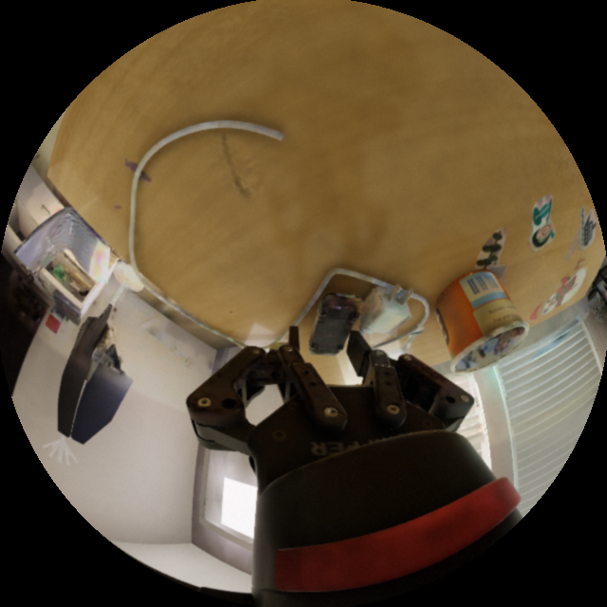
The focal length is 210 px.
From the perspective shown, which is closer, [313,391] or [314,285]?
[313,391]

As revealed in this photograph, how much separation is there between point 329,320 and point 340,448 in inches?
4.40

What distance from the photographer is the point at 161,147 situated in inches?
3.06

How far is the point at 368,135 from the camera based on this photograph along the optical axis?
7.8 centimetres

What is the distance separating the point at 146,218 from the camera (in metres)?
0.11

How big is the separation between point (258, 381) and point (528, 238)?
0.802ft

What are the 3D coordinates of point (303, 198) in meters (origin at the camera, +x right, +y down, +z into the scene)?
(0.000, -0.059, 0.109)

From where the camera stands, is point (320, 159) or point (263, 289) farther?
point (263, 289)

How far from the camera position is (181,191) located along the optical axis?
0.10 metres

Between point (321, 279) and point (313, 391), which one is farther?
point (321, 279)

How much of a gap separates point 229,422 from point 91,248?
1.39 m

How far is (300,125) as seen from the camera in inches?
3.03

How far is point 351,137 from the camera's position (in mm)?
80

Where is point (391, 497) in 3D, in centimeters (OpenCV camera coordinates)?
(1.5, 3.4, 2.4)

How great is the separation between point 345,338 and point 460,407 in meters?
0.12

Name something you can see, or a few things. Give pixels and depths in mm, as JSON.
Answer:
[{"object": "white cable", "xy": [138, 171], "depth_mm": 83}, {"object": "black toy car", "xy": [341, 318], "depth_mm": 164}, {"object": "small white charger plug", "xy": [375, 318], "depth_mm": 152}]

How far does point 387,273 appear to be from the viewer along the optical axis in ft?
0.49

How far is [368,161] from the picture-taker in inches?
3.53
